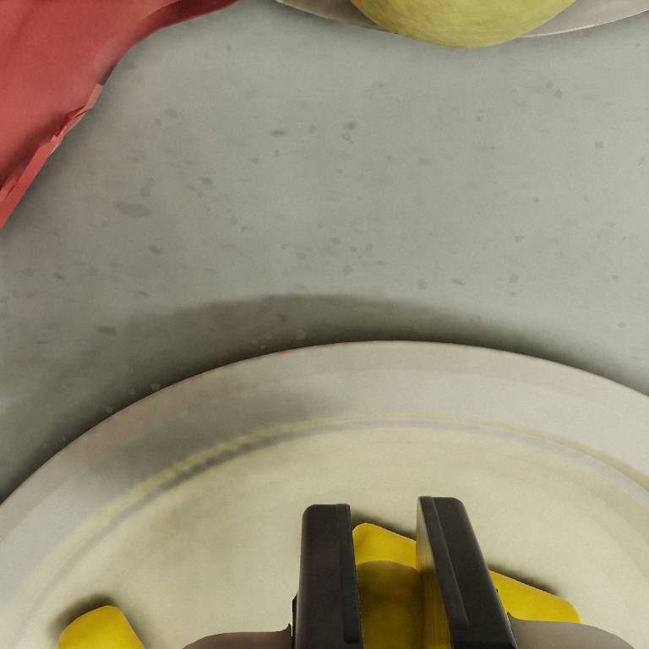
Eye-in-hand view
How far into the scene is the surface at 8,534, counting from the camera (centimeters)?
roughly 12.9 cm
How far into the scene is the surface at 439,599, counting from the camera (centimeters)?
roughly 8.0 cm
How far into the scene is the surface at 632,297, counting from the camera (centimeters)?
roughly 13.7 cm
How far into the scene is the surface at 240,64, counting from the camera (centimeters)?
roughly 12.9 cm
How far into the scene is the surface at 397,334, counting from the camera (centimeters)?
roughly 13.9 cm
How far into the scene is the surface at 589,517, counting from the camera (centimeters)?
roughly 14.2 cm
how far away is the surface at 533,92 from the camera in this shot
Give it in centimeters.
roughly 13.0 cm
